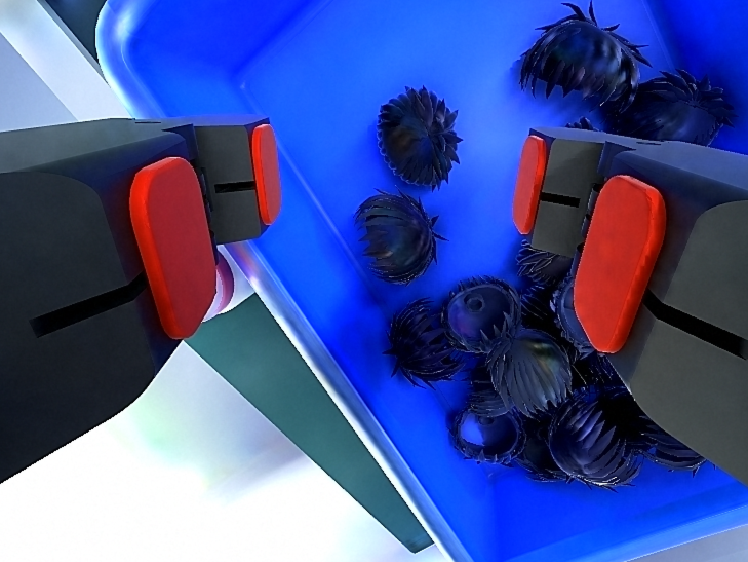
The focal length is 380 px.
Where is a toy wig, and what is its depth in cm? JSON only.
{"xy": [423, 132], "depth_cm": 21.6}
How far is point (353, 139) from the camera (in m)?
0.263
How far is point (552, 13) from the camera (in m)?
0.226
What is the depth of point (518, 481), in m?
0.319
